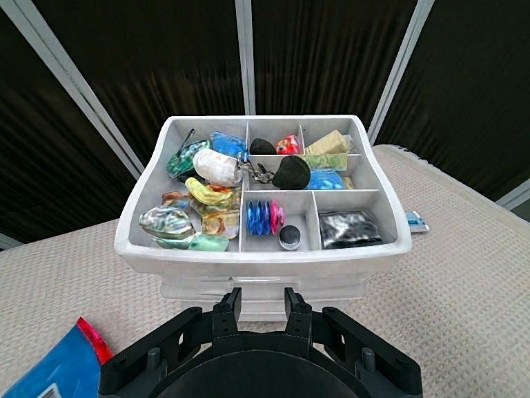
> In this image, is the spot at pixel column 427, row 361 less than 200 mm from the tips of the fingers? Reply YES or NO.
NO
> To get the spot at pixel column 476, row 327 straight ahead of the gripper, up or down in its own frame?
down
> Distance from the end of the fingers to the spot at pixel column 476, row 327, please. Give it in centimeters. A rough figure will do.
35 cm
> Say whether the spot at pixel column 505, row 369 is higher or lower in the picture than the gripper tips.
lower
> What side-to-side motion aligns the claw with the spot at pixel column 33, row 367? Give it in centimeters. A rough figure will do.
left by 27 cm
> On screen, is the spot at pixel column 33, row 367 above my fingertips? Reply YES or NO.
NO
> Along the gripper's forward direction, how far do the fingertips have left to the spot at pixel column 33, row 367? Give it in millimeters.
61 mm
